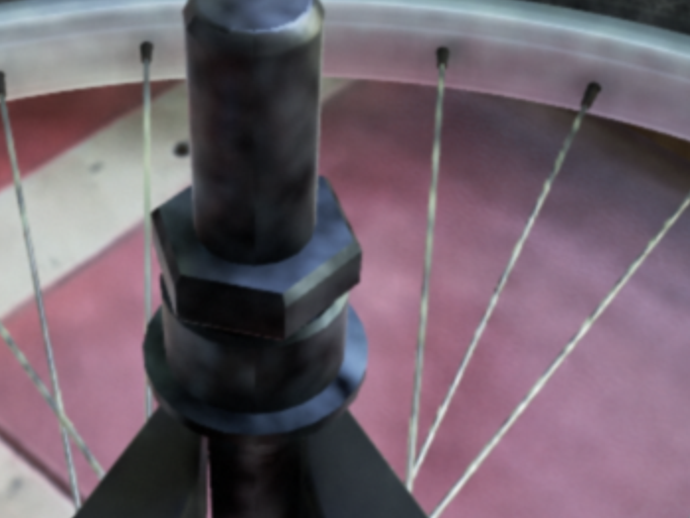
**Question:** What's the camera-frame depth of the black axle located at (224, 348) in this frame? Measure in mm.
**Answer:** 95 mm

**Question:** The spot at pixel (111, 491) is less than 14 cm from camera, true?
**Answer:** Yes

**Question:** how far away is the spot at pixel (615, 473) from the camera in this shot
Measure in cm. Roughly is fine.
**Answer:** 35 cm

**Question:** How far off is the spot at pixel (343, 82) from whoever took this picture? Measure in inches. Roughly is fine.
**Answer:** 18 in

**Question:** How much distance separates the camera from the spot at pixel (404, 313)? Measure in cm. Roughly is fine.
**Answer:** 39 cm

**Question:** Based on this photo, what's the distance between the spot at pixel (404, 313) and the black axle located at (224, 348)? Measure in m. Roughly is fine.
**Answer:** 0.29 m

